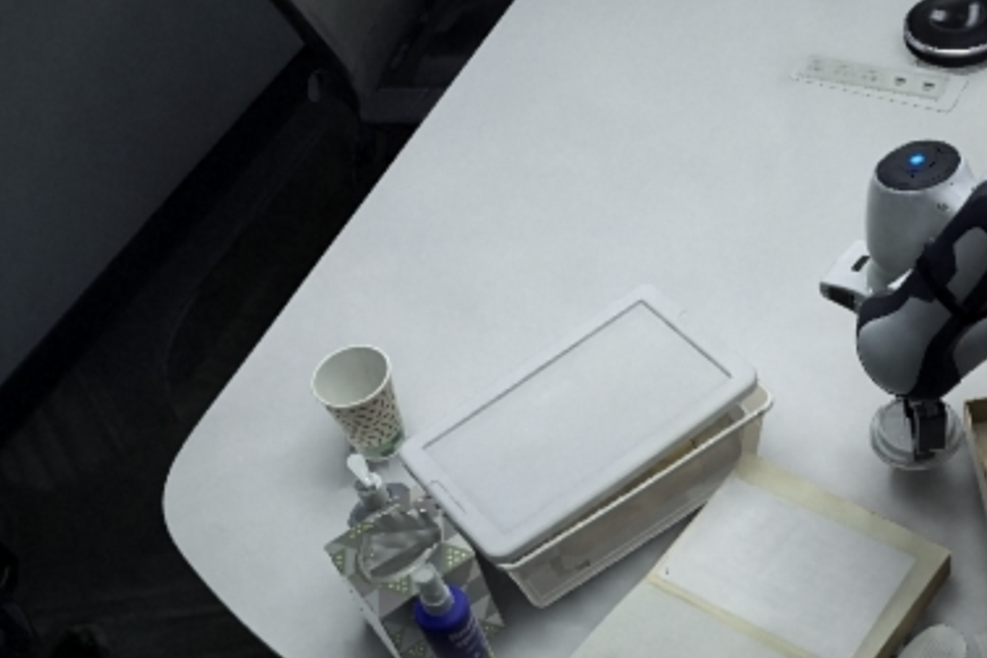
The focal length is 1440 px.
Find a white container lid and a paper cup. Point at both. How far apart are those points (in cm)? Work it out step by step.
White container lid: pixel (643, 348), depth: about 150.0 cm
Paper cup: pixel (345, 390), depth: about 161.5 cm
Gap across the image: about 33.5 cm
Depth gap = 161.5 - 150.0 = 11.5 cm
Straight-line distance = sqrt(gap across the image^2 + depth gap^2) = sqrt(33.5^2 + 11.5^2) = 35.4 cm
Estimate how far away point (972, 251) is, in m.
1.01
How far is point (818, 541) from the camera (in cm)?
142.4
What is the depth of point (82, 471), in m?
2.69
